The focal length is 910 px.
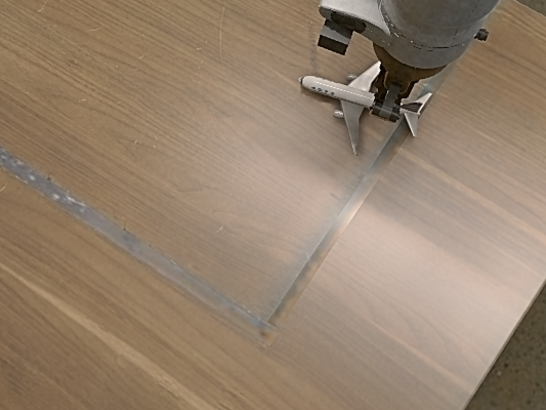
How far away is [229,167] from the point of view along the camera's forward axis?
1.008 metres

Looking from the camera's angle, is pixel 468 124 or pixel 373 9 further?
pixel 468 124

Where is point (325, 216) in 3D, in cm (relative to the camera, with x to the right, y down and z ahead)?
(5.6, 1.3, 97.8)

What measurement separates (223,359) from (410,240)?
0.759 feet

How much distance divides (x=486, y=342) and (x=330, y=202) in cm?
22.0

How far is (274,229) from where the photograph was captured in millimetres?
981

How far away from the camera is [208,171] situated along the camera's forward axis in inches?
39.75

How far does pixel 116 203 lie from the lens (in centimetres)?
101.3

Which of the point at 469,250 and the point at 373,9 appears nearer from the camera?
the point at 373,9

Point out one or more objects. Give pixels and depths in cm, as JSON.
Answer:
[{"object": "toy aeroplane", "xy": [358, 96], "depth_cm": 98.6}]

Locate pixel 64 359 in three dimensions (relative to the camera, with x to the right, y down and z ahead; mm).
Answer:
(-221, 163, 972)

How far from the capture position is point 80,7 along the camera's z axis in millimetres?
1088

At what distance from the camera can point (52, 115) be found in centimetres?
105.4

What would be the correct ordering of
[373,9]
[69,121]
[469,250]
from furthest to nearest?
[69,121] > [469,250] > [373,9]

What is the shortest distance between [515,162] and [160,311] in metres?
0.410

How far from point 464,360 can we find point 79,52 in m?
0.557

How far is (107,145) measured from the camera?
103.5cm

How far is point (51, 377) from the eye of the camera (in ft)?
3.175
